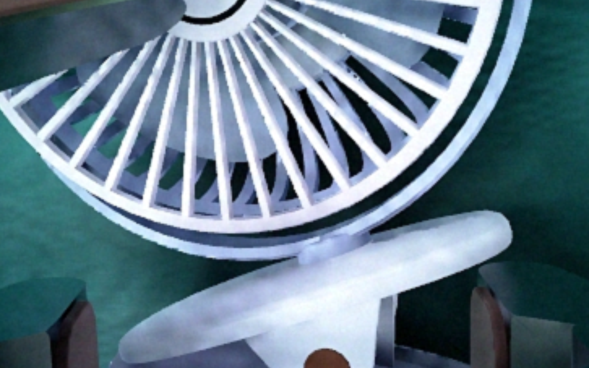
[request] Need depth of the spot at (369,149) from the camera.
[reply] roughly 0.17 m
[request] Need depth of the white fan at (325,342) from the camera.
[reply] roughly 0.16 m
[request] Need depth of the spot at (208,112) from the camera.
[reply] roughly 0.21 m
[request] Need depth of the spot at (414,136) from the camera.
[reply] roughly 0.17 m
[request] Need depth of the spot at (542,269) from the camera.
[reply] roughly 0.17 m
